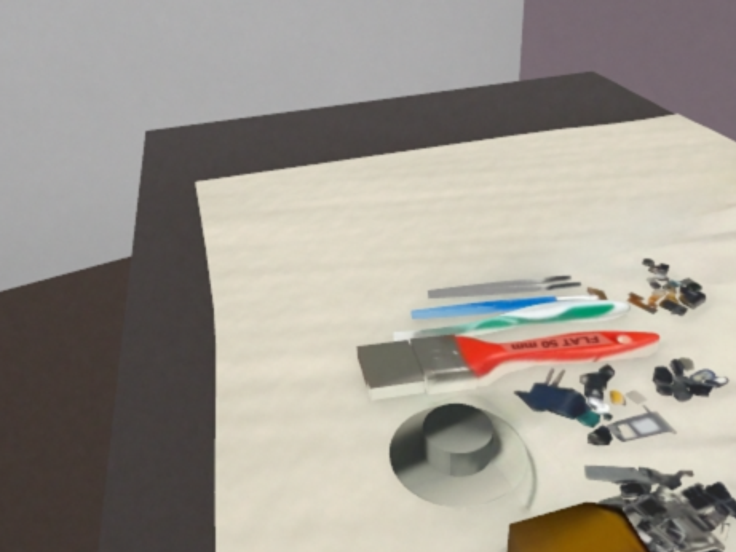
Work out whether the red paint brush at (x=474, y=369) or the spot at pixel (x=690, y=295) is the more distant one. The spot at pixel (x=690, y=295)
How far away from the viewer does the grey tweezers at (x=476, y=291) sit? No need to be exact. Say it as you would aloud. Twenty-two inches
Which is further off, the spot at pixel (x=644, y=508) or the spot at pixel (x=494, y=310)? The spot at pixel (x=494, y=310)
